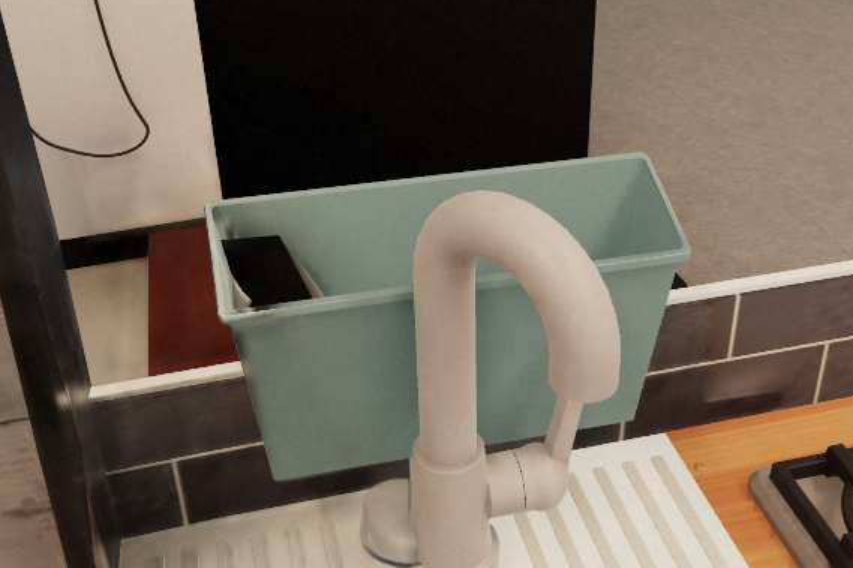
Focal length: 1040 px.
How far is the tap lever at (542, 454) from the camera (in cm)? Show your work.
Actual size ≈ 2.7 cm
Endpoints: (515, 449), (569, 459)
Size in the image = √((569 - 515)² + (459 - 449)²) = 55 px
Distance from the camera = focal length · actual size / size in the image = 1040 · 2.7 / 55 = 51.1 cm
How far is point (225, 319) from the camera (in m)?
0.447
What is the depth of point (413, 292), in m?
0.462
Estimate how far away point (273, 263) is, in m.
0.483
